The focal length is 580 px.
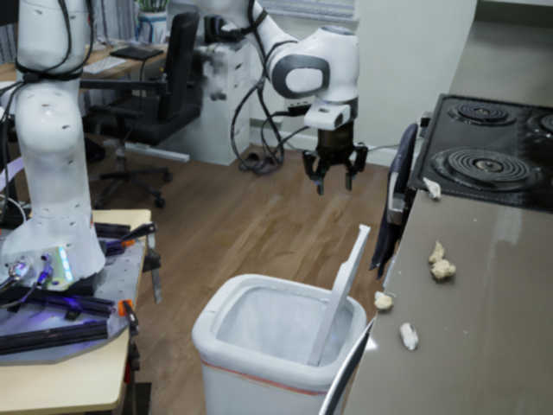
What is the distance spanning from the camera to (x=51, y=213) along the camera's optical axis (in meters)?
1.103

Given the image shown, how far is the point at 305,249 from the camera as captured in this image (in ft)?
9.005

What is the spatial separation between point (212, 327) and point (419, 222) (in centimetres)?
56.2

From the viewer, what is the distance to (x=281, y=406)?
133.1cm

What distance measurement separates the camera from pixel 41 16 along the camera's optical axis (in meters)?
0.948

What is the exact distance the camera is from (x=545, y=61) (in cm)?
234.3

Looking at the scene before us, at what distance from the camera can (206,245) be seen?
274.3cm

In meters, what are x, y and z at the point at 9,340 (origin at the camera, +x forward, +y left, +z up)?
(1.044, 0.482, -0.239)

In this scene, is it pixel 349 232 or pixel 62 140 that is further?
pixel 349 232

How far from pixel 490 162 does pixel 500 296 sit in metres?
0.529

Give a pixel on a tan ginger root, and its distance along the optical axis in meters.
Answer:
(439, 252), 1.034 meters

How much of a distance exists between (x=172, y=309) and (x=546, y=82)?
5.404ft

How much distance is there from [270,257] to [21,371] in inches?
67.36

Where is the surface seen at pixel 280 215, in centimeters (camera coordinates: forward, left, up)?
(302.2, -2.0, -4.3)

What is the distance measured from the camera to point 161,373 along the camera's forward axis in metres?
2.014

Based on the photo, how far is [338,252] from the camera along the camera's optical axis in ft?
8.948

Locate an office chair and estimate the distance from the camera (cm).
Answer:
[169,122], 280.2 cm

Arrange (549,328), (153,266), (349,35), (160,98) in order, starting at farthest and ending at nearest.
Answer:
1. (160,98)
2. (153,266)
3. (349,35)
4. (549,328)

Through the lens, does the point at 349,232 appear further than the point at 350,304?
Yes
